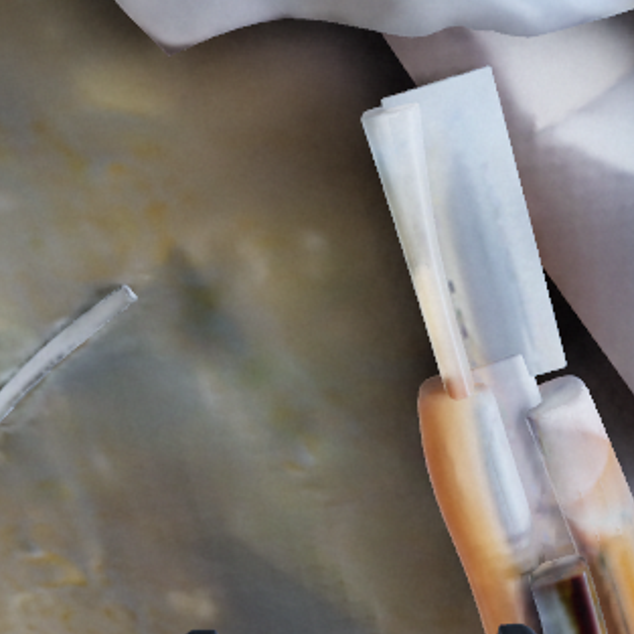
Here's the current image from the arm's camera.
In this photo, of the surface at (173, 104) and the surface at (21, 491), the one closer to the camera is the surface at (173, 104).
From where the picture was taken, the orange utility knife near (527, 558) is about one hundred fifty-eight millimetres away.
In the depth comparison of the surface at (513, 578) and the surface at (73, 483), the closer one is the surface at (513, 578).
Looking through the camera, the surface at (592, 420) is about one hundred fifty-three millimetres away.
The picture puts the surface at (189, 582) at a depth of one hundred eighty-nine millimetres.
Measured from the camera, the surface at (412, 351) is one hundred sixty-eight millimetres away.
